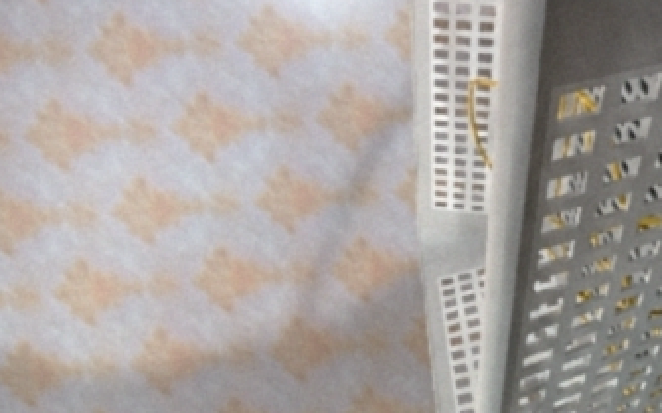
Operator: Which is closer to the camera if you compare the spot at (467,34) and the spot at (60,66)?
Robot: spot at (467,34)
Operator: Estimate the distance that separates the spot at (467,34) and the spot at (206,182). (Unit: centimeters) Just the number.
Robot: 29.9
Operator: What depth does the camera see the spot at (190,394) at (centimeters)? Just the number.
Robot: 60.5
